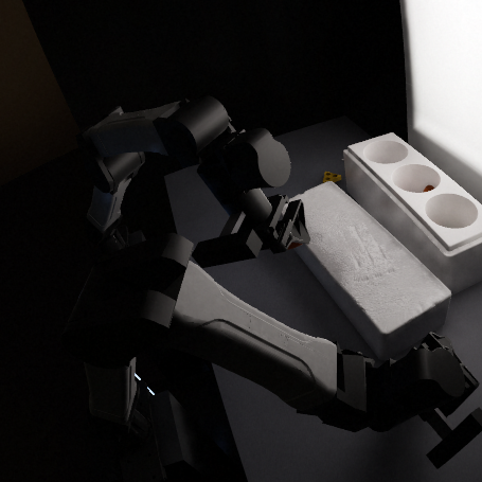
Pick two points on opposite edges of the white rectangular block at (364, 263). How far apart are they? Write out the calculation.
Actual size: about 16.0 cm
Opposite edges: (327, 292), (396, 239)
Size in pixels = sqrt((396 - 327)^2 + (292 - 239)^2) = 87 px
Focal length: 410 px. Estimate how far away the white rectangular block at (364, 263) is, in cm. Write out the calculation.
Distance = focal length * actual size / size in pixels = 410 * 16.0 / 87 = 75.4 cm
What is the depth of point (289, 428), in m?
0.600
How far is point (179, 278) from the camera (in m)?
0.335
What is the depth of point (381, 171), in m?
0.795
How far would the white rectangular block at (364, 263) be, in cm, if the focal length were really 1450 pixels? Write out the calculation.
Distance = focal length * actual size / size in pixels = 1450 * 16.0 / 87 = 266.7 cm
